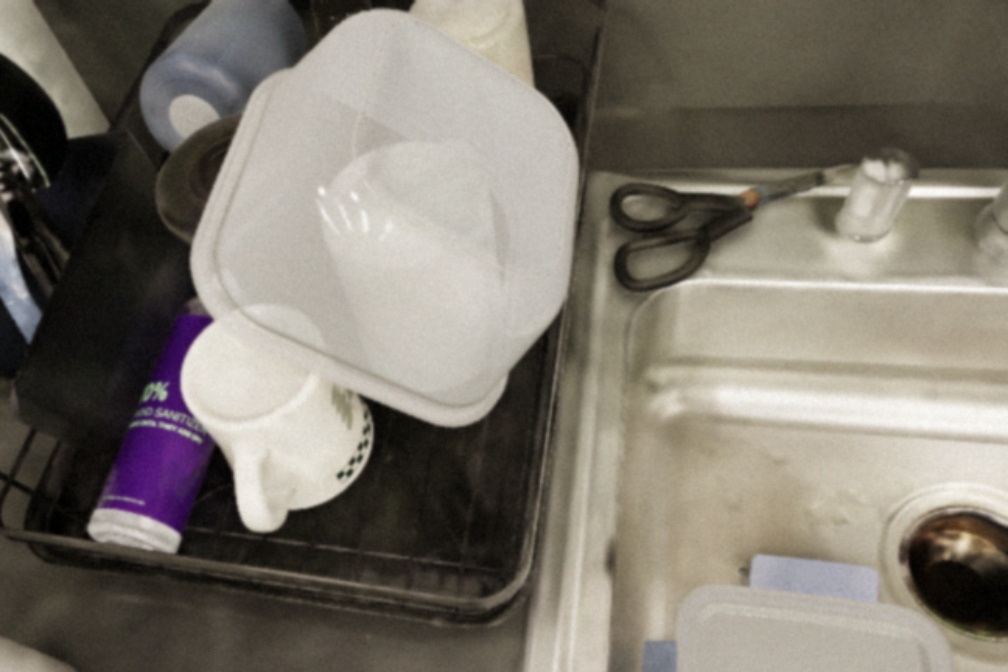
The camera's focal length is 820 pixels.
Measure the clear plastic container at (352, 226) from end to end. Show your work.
True span ≈ 18.0 cm
Opposite edges: (233, 138), (569, 282)
Apparent span = √((569 - 233)² + (282 - 138)²) = 366 px
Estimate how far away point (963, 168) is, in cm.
53.8
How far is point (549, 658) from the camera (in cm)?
42.2
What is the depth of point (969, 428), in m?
0.576
